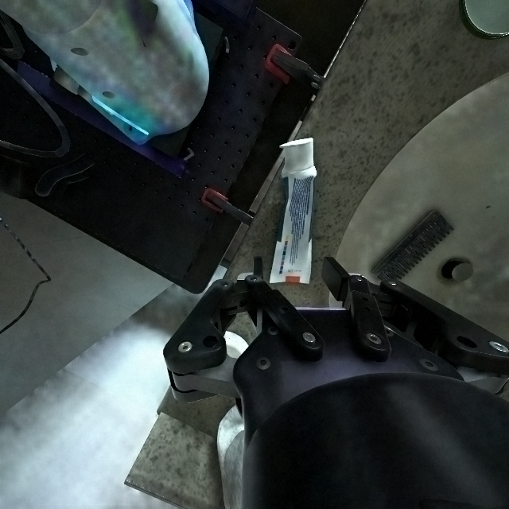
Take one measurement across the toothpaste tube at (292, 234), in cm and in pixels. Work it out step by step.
Actual span ≈ 12.7 cm
Edges: (290, 281), (296, 173)
Span in pixels = √((296 − 290)² + (281 − 173)²) = 108 px
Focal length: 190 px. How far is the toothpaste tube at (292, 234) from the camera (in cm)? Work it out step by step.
Distance = focal length × actual span ÷ span in pixels = 190 × 12.7 ÷ 108 = 22.3 cm
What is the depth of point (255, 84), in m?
0.28
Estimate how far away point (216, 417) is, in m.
0.31
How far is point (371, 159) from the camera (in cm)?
20.2
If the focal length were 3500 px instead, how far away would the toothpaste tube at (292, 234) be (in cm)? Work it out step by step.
Distance = focal length × actual span ÷ span in pixels = 3500 × 12.7 ÷ 108 = 411.6 cm
